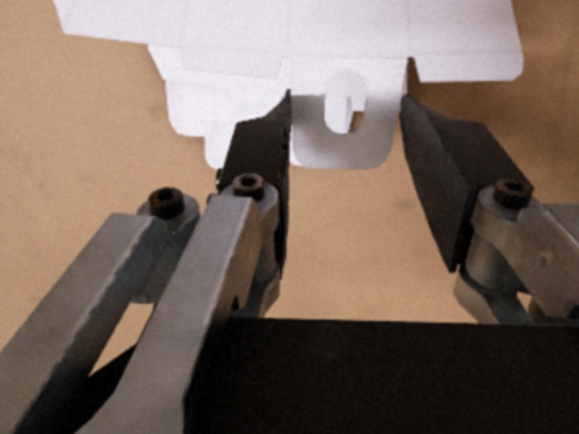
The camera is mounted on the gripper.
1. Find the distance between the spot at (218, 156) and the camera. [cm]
24.1 centimetres from the camera.
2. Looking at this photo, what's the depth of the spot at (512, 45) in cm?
11.2 centimetres or so.
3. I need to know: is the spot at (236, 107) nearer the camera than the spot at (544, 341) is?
No
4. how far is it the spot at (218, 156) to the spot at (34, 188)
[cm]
It's about 11.9 centimetres.
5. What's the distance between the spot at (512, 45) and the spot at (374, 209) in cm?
Approximately 15.3 centimetres.
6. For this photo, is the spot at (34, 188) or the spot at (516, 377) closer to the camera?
The spot at (516, 377) is nearer.
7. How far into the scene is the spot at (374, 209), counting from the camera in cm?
Maybe 25.9 centimetres.
